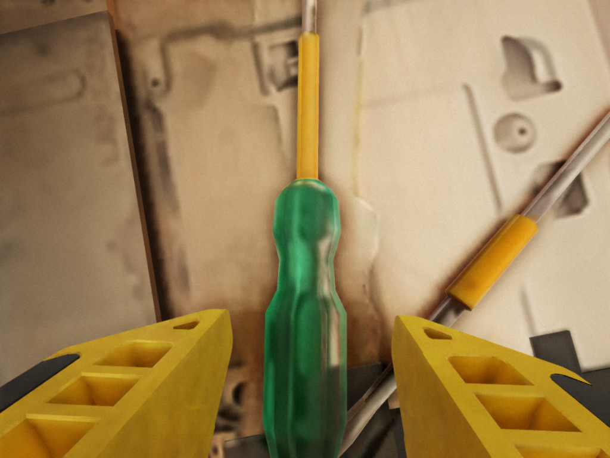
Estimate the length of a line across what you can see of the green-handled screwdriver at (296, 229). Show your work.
Real size ~ 2.2 cm
Endpoints: (272, 229), (340, 229)
Size in the image = 340 - 272 = 68 px
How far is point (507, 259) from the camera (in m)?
0.112
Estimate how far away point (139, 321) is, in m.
0.116
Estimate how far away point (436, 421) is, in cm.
6.1
